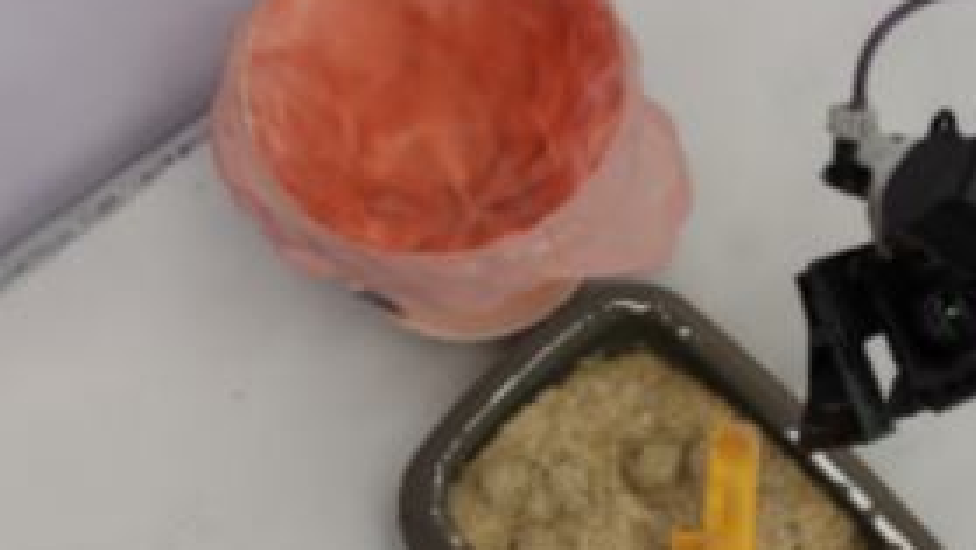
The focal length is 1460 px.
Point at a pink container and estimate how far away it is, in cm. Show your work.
Position in the image: (369, 8)
Opposite edges: (216, 166), (639, 60)
Size in the image = √((639 − 216)² + (166 − 60)²) = 436 px
True size ≈ 26.7 cm
Distance = focal length × true size ÷ size in the image = 1460 × 26.7 ÷ 436 = 89.4 cm
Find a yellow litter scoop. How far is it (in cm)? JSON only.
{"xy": [732, 495], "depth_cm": 87.9}
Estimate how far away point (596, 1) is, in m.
0.922
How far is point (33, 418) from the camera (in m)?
1.073
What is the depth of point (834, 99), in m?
1.163
